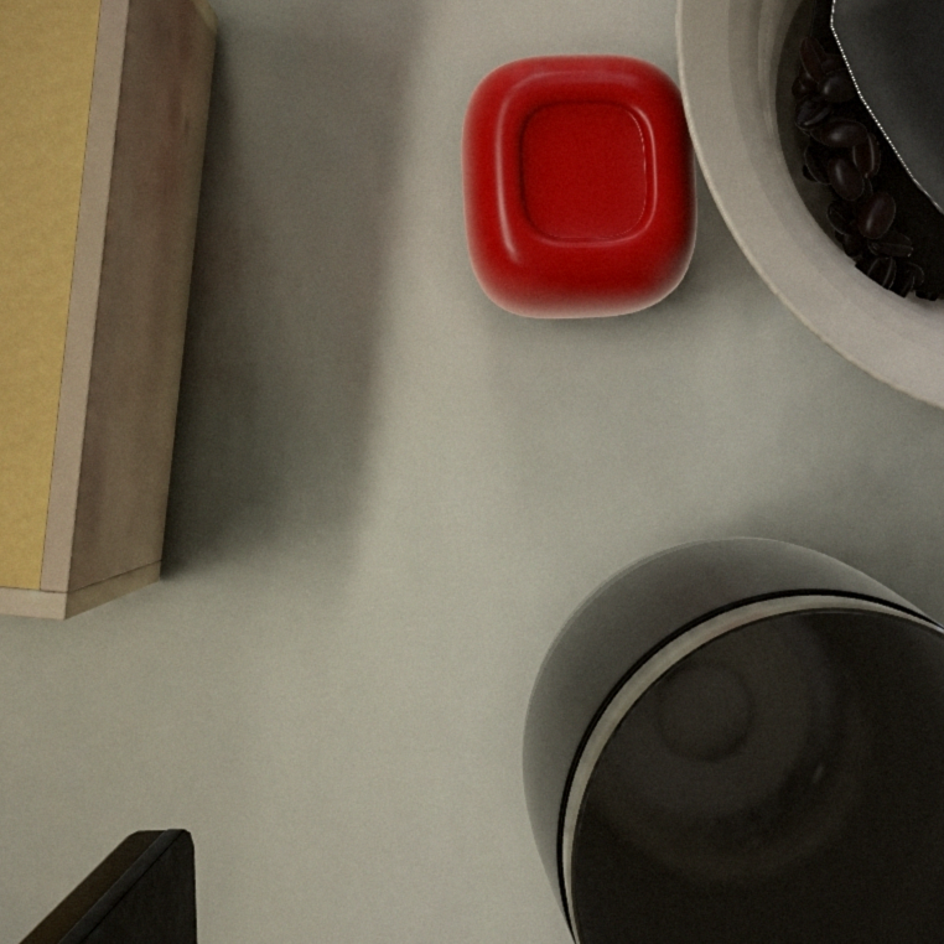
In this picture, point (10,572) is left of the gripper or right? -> left
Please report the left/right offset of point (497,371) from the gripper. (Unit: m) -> left by 0.025 m
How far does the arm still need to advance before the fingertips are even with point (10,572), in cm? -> 7.2 cm
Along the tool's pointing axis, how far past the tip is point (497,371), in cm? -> 14.6 cm
